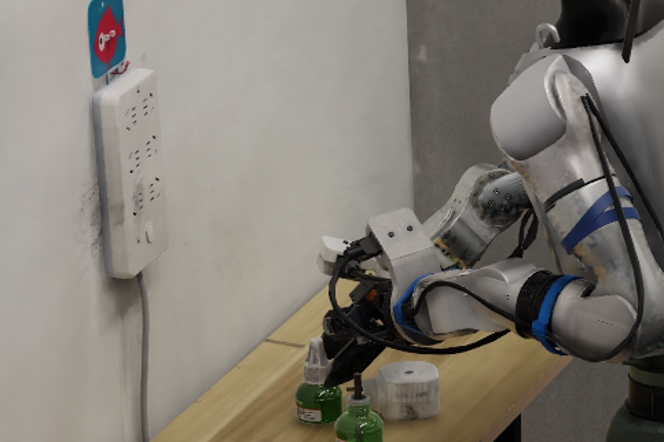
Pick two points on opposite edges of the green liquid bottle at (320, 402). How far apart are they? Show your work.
Actual size ≈ 4.4 cm
Edge pixels: (295, 402), (342, 402)
Size in pixels = 342 - 295 = 47 px
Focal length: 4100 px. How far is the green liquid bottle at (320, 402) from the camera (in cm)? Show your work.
Distance from the camera = focal length * actual size / size in pixels = 4100 * 4.4 / 47 = 383.8 cm
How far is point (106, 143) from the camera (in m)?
3.70
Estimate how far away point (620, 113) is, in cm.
349.4
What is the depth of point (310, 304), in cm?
418.6
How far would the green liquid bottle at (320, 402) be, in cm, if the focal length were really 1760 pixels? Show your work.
Distance from the camera = focal length * actual size / size in pixels = 1760 * 4.4 / 47 = 164.8 cm
